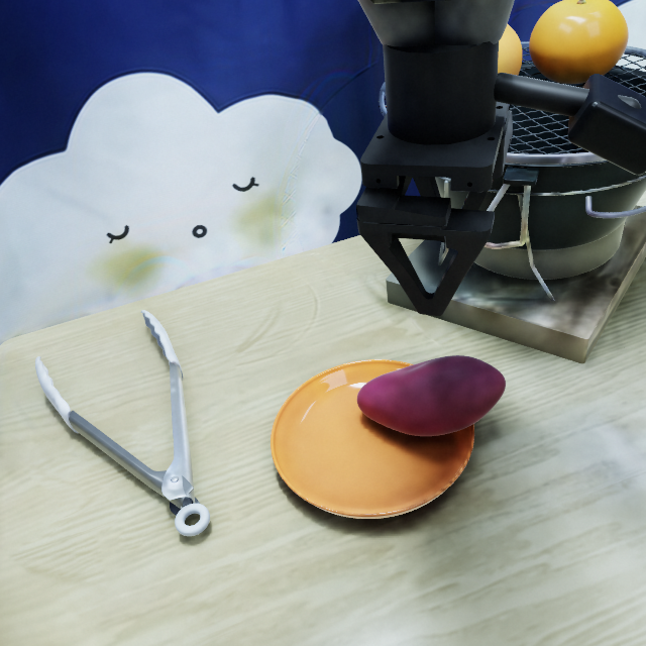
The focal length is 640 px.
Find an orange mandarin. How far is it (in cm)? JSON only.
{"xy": [580, 52], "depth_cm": 50.8}
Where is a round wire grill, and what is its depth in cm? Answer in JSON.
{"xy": [523, 158], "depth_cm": 43.3}
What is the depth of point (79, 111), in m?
0.554
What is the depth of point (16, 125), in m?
0.556
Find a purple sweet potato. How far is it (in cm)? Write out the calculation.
Position in the image: (404, 406)
Edges: (365, 415), (505, 380)
Size in the image = √((505 - 365)² + (415 - 380)²) = 144 px
Real size ≈ 10.7 cm
Distance = focal length · real size / size in the image = 640 · 10.7 / 144 = 47.6 cm
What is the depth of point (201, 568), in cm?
42.8
